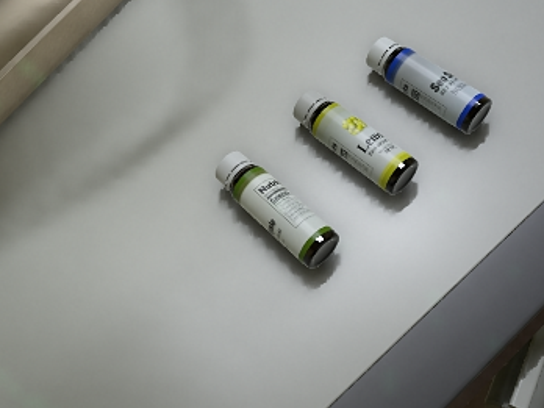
Give me the depth of the white bottle seen at (x=368, y=141). Report lengths in mm.
Answer: ~339 mm
The surface at (x=344, y=21) nearer to the lens than the surface at (x=66, y=255)?
Answer: no
Tell which is farther away: the surface at (x=118, y=28) or the surface at (x=268, y=164).
Answer: the surface at (x=118, y=28)
camera to the surface at (x=107, y=293) distance pls
Report lengths in mm.
Answer: ~332 mm
